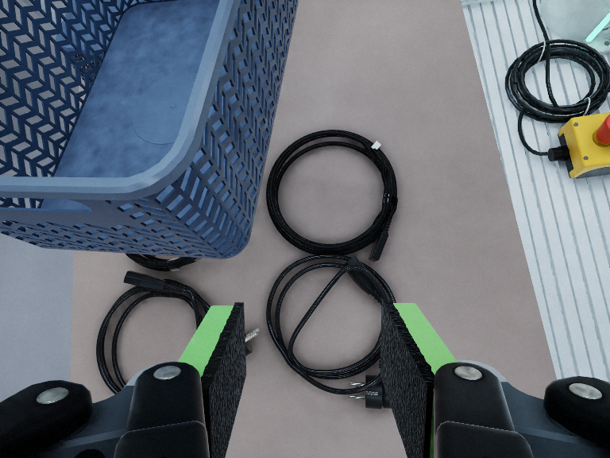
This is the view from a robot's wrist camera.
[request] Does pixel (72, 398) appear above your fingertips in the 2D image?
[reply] No
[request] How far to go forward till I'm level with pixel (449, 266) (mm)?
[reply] Approximately 401 millimetres
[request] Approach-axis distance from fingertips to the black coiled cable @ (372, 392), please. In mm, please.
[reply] Approximately 318 millimetres
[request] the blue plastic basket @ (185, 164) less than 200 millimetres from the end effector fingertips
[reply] Yes
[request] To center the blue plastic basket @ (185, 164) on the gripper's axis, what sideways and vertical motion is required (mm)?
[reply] 54 millimetres left, 48 millimetres up
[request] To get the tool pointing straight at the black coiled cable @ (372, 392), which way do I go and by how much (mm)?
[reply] 72 millimetres right, 208 millimetres down
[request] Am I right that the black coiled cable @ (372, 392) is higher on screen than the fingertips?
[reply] No
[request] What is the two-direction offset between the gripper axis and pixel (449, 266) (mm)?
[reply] 176 millimetres right, 88 millimetres down
